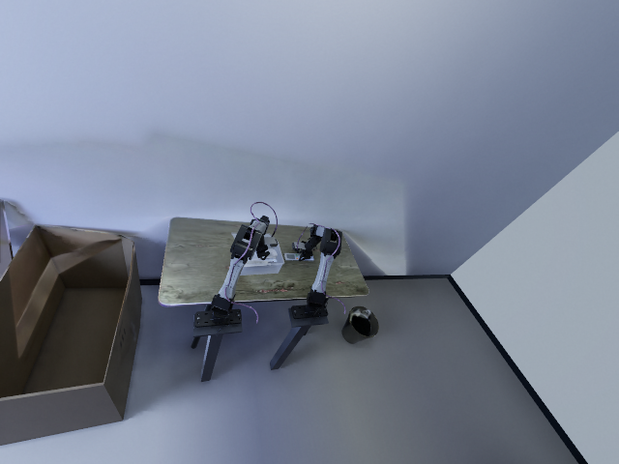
[INFO] the point at x=30, y=378 / the waste bin @ x=356, y=322 distance: 2.0 m.
[INFO] farther of the point at x=30, y=378 and the waste bin @ x=356, y=322: The waste bin @ x=356, y=322.
[INFO] the point at x=134, y=384 depth: 1.5 m.
[INFO] camera depth of the point at x=85, y=318: 1.7 m.
[INFO] distance the point at x=85, y=318 to the point at x=280, y=280: 1.3 m.
[INFO] the point at x=103, y=441 to the point at x=134, y=384 straight line: 0.3 m.
[INFO] the point at x=399, y=450 rearward offset from the point at x=103, y=441: 0.4 m.
